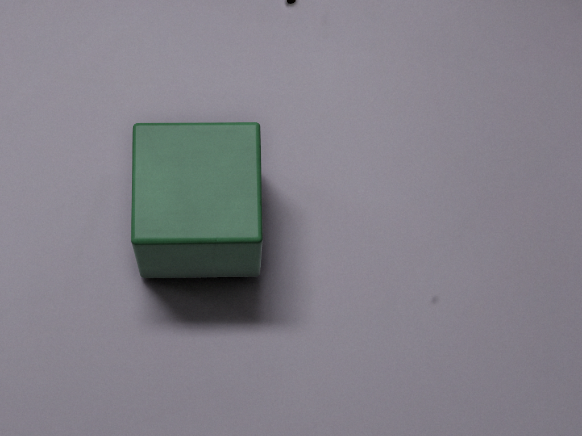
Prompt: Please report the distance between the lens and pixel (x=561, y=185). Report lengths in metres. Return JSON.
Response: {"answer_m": 0.432}

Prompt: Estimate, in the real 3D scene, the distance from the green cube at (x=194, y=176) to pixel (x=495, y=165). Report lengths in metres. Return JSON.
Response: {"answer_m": 0.113}

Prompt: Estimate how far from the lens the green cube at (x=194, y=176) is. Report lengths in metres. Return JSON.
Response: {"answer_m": 0.383}

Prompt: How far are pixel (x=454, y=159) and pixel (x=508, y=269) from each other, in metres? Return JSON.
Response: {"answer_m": 0.043}

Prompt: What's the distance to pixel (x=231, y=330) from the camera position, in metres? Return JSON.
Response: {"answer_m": 0.410}

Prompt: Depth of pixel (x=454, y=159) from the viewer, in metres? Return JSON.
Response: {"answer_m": 0.433}

